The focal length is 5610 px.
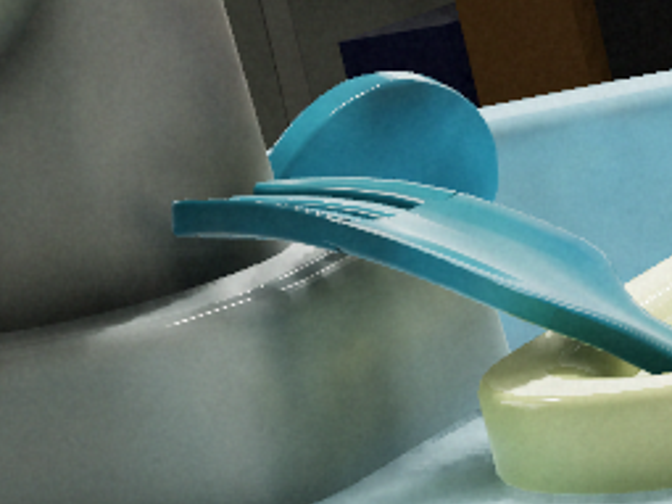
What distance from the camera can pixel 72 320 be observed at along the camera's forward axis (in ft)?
1.422

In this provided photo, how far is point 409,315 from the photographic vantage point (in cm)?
44.1

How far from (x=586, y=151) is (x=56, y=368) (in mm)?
233

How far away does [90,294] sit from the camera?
1.421ft

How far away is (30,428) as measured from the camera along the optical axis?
42.6 cm

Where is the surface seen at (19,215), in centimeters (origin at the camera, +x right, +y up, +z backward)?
(-2.4, 0.3, -43.3)

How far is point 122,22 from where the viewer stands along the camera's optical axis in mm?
432

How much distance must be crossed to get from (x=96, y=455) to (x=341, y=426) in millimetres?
19

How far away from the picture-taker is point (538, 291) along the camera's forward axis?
0.413m

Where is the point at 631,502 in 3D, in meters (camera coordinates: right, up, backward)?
(0.021, -0.018, -0.393)

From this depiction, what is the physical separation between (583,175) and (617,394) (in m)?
0.258

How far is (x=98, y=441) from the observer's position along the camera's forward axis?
1.388 ft

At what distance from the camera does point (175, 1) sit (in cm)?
43.6

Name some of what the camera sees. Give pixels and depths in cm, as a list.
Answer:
- blue toy fork (475, 241): 42.3 cm
